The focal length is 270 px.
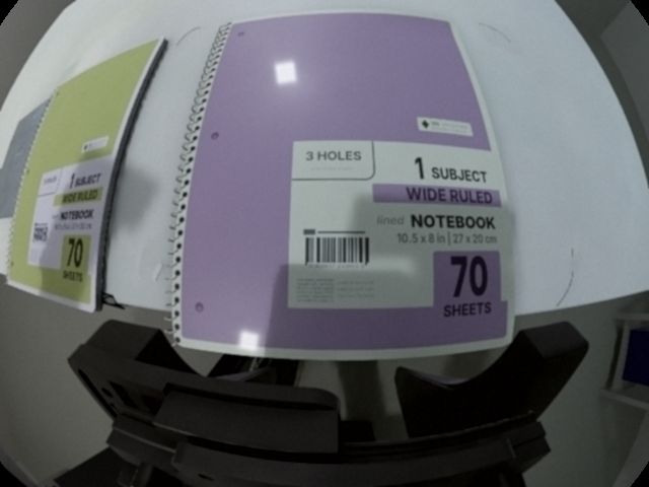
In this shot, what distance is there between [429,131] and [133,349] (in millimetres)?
173

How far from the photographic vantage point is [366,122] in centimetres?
14.9

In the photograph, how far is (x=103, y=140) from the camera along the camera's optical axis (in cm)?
16.0

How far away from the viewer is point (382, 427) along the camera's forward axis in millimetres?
788

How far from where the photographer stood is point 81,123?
0.548 feet

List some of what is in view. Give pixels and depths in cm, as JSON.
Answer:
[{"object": "green notebook", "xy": [67, 177], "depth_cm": 15.8}, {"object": "purple notebook", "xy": [298, 235], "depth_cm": 14.1}]

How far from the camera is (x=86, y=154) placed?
0.524ft

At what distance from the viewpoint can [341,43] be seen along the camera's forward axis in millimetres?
161

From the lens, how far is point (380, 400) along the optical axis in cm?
80.6

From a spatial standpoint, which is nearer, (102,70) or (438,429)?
(438,429)

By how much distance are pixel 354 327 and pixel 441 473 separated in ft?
0.36

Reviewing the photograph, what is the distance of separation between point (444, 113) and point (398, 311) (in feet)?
0.42

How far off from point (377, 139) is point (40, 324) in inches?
76.45

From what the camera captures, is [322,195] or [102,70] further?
[102,70]

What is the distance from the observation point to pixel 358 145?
0.483 feet

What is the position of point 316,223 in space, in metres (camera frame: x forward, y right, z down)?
(0.141, -0.004, -0.010)

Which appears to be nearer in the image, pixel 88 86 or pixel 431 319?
pixel 431 319

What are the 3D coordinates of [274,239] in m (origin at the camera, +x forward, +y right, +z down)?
(0.141, -0.027, -0.002)
